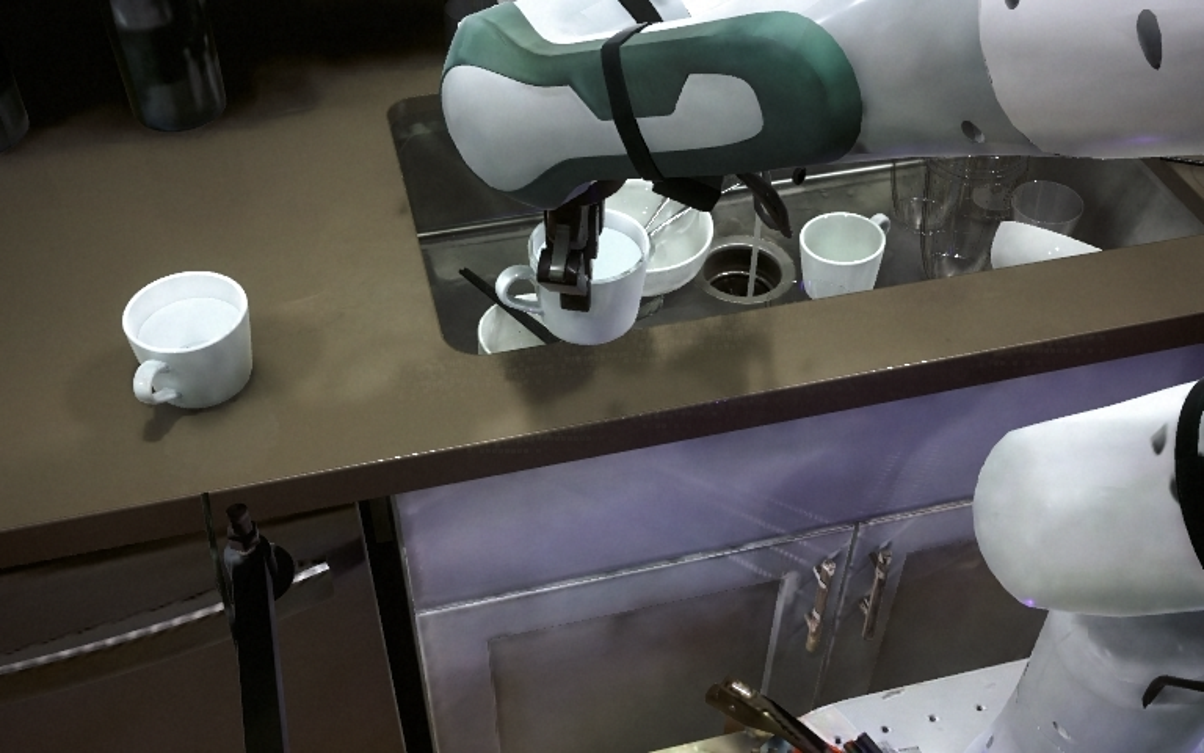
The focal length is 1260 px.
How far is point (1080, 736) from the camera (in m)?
0.764
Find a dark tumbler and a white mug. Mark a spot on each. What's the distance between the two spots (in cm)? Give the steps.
Dark tumbler: at (168, 54), depth ≈ 117.4 cm
White mug: at (170, 333), depth ≈ 96.3 cm
Offset across the image ≈ 27.7 cm
Depth offset = 117.4 - 96.3 = 21.1 cm
Total distance = sqrt(offset across the image^2 + depth offset^2) = sqrt(27.7^2 + 21.1^2) = 34.8 cm
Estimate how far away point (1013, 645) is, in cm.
142.6
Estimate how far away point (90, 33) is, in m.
1.308
